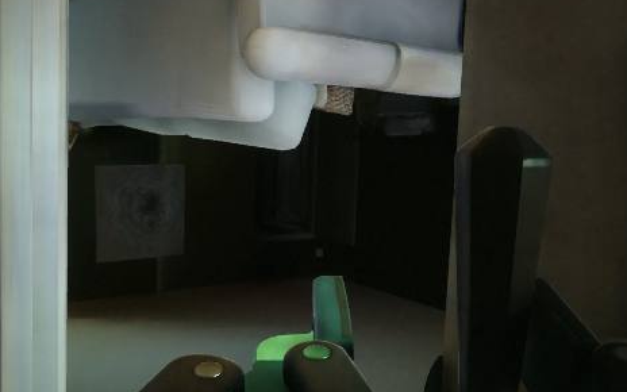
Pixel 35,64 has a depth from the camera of 872 mm.
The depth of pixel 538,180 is 147 mm.
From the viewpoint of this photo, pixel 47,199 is 898 mm away.
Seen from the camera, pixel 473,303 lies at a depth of 151 mm.
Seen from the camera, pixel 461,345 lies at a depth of 157 mm.
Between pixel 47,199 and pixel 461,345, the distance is 829 mm.
